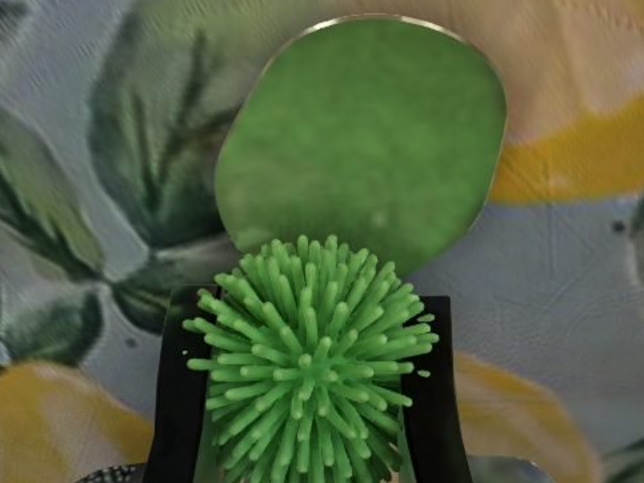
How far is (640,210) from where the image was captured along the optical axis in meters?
0.151

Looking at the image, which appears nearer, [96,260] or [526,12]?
[526,12]

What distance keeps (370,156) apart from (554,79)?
28mm

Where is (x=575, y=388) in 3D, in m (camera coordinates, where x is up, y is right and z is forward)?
(-0.027, 0.046, 0.178)

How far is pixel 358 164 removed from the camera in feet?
0.455

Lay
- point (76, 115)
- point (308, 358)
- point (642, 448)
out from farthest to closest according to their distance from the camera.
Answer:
1. point (642, 448)
2. point (76, 115)
3. point (308, 358)

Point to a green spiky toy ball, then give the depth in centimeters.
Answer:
[342, 352], 13.0 centimeters

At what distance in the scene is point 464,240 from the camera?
15.6 cm

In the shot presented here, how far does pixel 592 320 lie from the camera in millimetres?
167

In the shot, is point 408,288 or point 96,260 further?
point 96,260

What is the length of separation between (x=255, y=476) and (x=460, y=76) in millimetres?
59

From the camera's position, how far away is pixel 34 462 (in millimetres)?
197

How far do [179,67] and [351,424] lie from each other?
0.054 meters

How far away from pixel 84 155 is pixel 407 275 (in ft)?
0.178

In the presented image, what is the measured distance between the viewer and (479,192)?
132 mm

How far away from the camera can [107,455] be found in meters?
0.196

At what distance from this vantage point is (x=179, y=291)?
0.471 ft

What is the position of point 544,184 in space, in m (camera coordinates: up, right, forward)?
(0.009, 0.034, 0.148)
